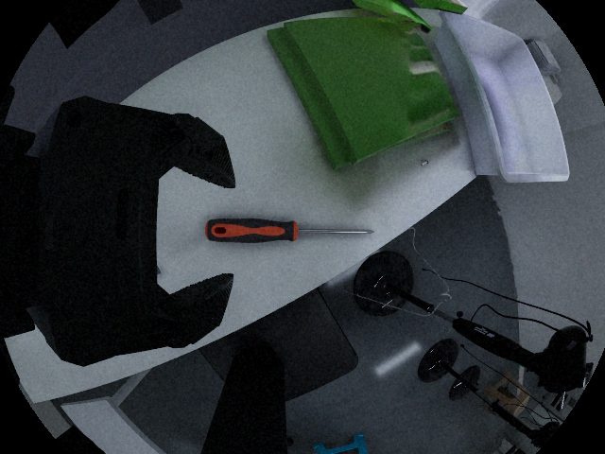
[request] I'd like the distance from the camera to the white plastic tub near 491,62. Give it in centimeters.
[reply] Roughly 26.9 cm
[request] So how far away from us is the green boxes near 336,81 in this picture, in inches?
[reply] Roughly 8.9 in
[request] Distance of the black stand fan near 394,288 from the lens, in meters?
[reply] Roughly 1.086 m
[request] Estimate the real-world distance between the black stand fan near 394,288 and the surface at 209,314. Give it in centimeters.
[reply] Roughly 113.1 cm
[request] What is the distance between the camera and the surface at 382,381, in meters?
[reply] Roughly 1.228 m
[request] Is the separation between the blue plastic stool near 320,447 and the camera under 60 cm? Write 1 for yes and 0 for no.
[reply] 0
